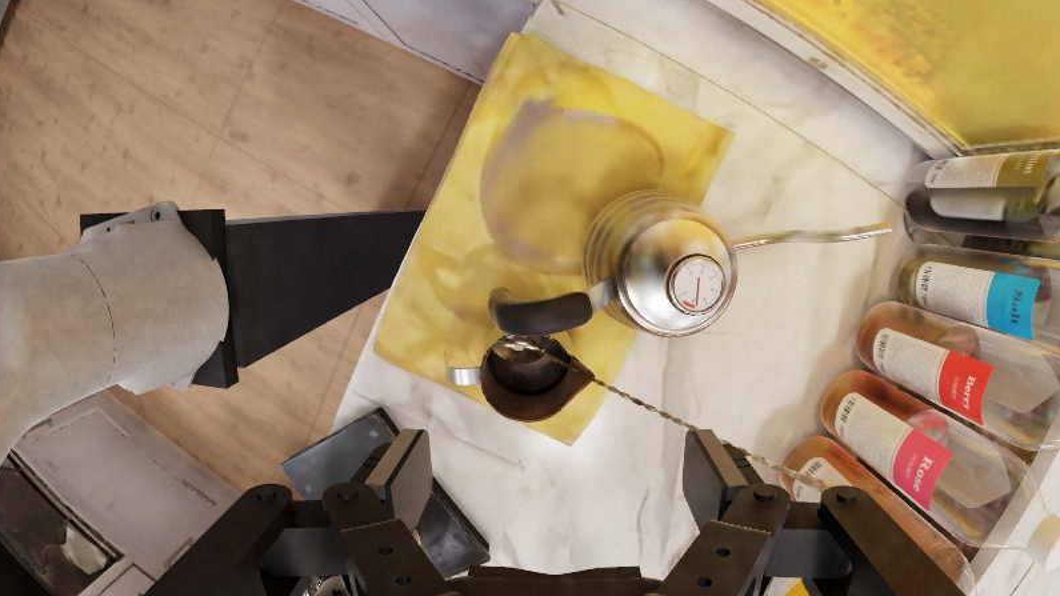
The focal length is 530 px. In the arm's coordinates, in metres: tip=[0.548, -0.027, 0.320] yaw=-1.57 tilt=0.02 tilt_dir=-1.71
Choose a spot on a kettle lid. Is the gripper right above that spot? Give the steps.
Kettle lid: at (686, 270)
Spot straight below the gripper: (552, 293)
Gap right in the image: about 0.074 m
Gap up in the image: about 0.038 m
Image right, in the arm's axes = (cos(yaw), sin(yaw)) = (cos(-1.57), sin(-1.57)) = (0.001, -1.000)
Image up, in the arm's axes = (-sin(yaw), cos(yaw)) = (1.000, 0.001)
Move = gap right * image right + gap up * image up = 0.074 * (0.001, -1.000) + 0.038 * (1.000, 0.001) = (0.038, -0.074) m
New position = tip + move = (0.548, -0.027) + (0.038, -0.074) = (0.586, -0.101) m
Length of the move = sqrt(0.038^2 + (-0.074)^2) = 0.083 m
Lined up (within 0.02 m)? 0.083 >= 0.02, so no
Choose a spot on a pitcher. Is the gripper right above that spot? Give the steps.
Pitcher: at (560, 384)
Spot straight below the gripper: (552, 293)
Gap right in the image: about 0.007 m
Gap up in the image: about -0.075 m
Image right, in the arm's axes = (cos(yaw), sin(yaw)) = (cos(-1.57), sin(-1.57)) = (0.001, -1.000)
Image up, in the arm's axes = (-sin(yaw), cos(yaw)) = (1.000, 0.001)
Move = gap right * image right + gap up * image up = 0.007 * (0.001, -1.000) + (-0.075) * (1.000, 0.001) = (-0.075, -0.007) m
New position = tip + move = (0.548, -0.027) + (-0.075, -0.007) = (0.473, -0.034) m
Length of the move = sqrt((-0.075)^2 + (-0.007)^2) = 0.075 m
Lined up (within 0.02 m)? 0.075 >= 0.02, so no
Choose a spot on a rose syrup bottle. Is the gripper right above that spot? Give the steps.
Rose syrup bottle: at (942, 450)
Spot straight below the gripper: (552, 293)
Gap right in the image: about 0.269 m
Gap up in the image: about -0.092 m
Image right, in the arm's axes = (cos(yaw), sin(yaw)) = (cos(-1.57), sin(-1.57)) = (0.001, -1.000)
Image up, in the arm's axes = (-sin(yaw), cos(yaw)) = (1.000, 0.001)
Move = gap right * image right + gap up * image up = 0.269 * (0.001, -1.000) + (-0.092) * (1.000, 0.001) = (-0.092, -0.269) m
New position = tip + move = (0.548, -0.027) + (-0.092, -0.269) = (0.456, -0.296) m
Length of the move = sqrt((-0.092)^2 + (-0.269)^2) = 0.284 m
Lined up (within 0.02 m)? 0.284 >= 0.02, so no
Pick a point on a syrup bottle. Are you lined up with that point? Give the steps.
Syrup bottle: at (971, 203)
Spot straight below the gripper: (552, 293)
Gap right in the image: about 0.342 m
Gap up in the image: about 0.079 m
Image right, in the arm's axes = (cos(yaw), sin(yaw)) = (cos(-1.57), sin(-1.57)) = (0.001, -1.000)
Image up, in the arm's axes = (-sin(yaw), cos(yaw)) = (1.000, 0.001)
Move = gap right * image right + gap up * image up = 0.342 * (0.001, -1.000) + 0.079 * (1.000, 0.001) = (0.079, -0.342) m
New position = tip + move = (0.548, -0.027) + (0.079, -0.342) = (0.627, -0.369) m
Length of the move = sqrt(0.079^2 + (-0.342)^2) = 0.351 m
Lined up (within 0.02 m)? 0.351 >= 0.02, so no
